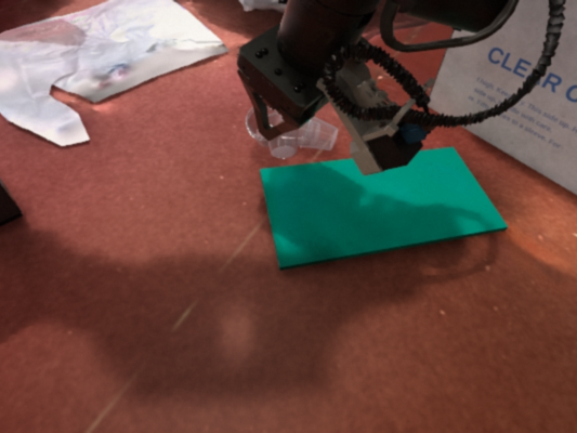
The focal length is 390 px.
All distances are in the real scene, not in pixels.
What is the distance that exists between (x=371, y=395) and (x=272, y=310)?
103 mm

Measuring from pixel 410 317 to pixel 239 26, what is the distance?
543 mm

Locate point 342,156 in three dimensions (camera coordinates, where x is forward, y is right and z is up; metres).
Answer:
(0.459, 0.064, 0.071)

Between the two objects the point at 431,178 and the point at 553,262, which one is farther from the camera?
the point at 431,178

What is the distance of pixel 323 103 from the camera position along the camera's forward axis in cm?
30.5

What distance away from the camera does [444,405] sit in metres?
0.29

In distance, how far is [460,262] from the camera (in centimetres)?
37.3

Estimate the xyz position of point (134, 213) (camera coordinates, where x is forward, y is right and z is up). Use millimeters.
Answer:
(390, -155, 3)

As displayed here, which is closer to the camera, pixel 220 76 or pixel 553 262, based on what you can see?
pixel 553 262

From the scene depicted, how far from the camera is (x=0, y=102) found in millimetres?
477

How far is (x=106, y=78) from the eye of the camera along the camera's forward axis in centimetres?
51.9

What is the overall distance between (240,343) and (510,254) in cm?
27.4

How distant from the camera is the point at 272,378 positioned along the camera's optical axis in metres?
0.30

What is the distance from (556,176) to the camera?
44.5cm

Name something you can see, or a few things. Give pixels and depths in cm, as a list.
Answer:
- white sheet (7, 75): 51.2 cm
- cup (323, 130): 43.9 cm
- teal board (354, 209): 40.0 cm

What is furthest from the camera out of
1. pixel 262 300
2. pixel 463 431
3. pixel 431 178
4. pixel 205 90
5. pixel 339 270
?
pixel 205 90

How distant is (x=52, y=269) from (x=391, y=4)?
0.34 metres

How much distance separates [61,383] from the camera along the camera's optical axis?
0.945 feet
